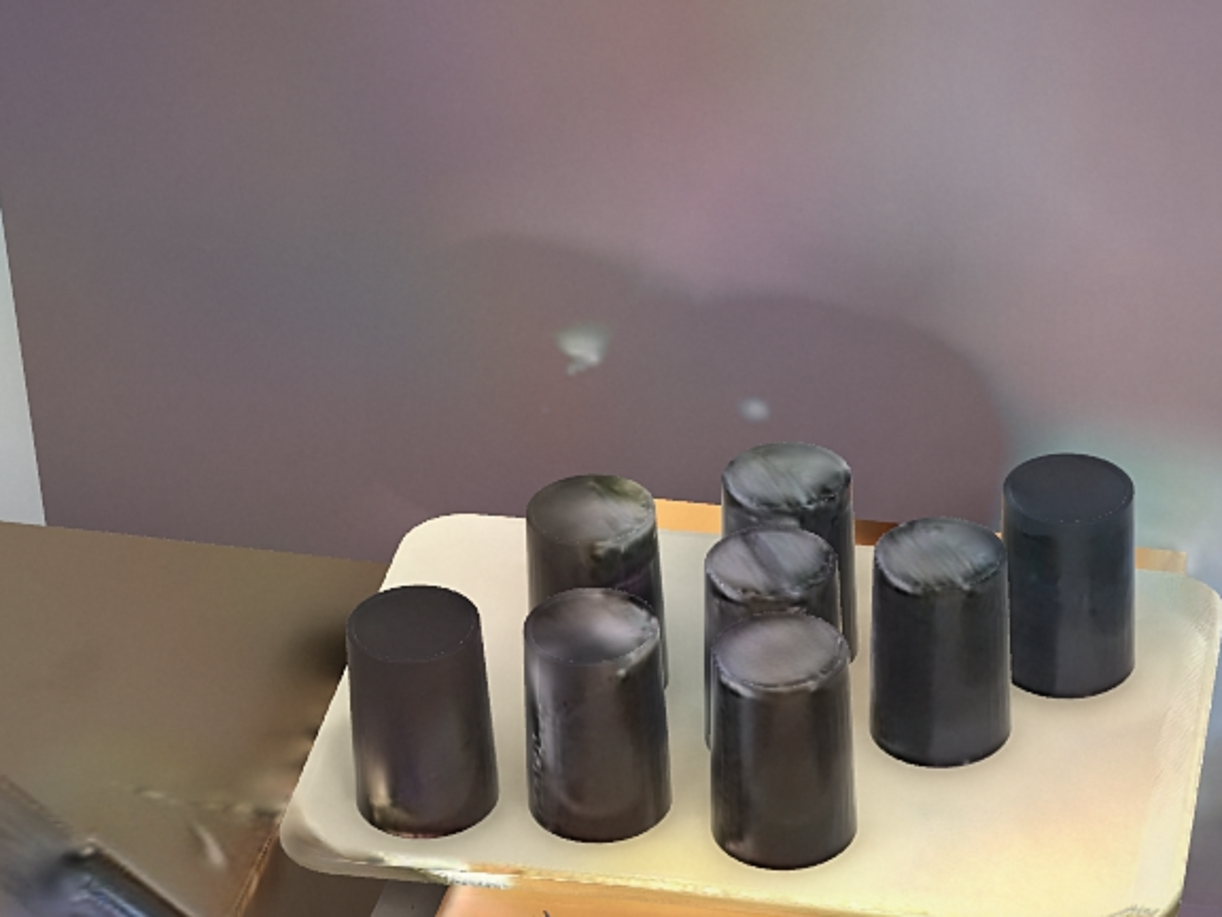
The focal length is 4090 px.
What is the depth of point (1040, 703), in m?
2.040
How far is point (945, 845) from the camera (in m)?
1.949
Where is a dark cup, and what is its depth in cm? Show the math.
Location: (1087, 497)
Edge pixels: (1067, 452), (1067, 698)
Size in pixels = 698 − 452 = 246 px
Physical size ≈ 12.2 cm
Distance from the camera = focal length × physical size / size in pixels = 4090 × 12.2 / 246 = 202.8 cm
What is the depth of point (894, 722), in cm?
199.5
